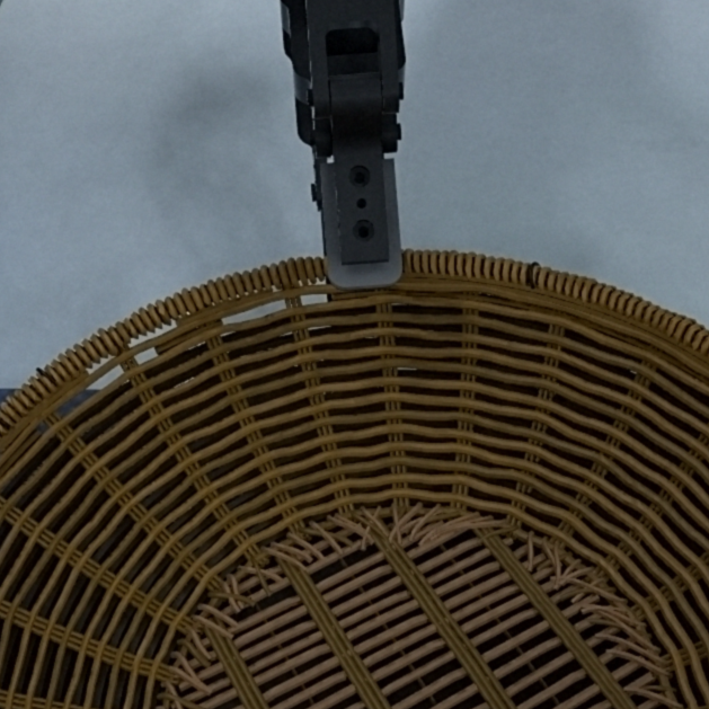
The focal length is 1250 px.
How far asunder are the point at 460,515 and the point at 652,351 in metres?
0.079

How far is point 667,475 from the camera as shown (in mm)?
383

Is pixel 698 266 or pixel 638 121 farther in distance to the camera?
pixel 638 121

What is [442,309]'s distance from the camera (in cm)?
41.0

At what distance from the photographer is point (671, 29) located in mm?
584

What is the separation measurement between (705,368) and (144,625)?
0.610ft

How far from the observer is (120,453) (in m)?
0.383

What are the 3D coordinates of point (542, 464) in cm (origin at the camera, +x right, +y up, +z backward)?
(6.0, -3.5, -39.6)

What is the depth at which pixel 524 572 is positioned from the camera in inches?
14.93

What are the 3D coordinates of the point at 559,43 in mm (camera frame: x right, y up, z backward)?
(94, 142, -578)

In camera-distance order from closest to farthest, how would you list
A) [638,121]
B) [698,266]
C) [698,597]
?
1. [698,597]
2. [698,266]
3. [638,121]

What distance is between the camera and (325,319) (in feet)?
1.334

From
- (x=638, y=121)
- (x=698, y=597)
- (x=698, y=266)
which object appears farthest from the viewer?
(x=638, y=121)

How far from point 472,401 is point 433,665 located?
88 millimetres

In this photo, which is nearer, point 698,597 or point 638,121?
point 698,597

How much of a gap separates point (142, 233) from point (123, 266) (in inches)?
0.76

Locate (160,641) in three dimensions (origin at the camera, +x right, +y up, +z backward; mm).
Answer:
(-57, -85, -364)

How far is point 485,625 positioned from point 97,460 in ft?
0.420

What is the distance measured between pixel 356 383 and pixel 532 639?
9.9 centimetres

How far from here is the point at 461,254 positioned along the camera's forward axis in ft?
1.335

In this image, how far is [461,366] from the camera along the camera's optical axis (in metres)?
0.406

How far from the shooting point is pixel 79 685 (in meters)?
0.348

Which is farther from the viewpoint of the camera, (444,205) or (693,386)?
(444,205)
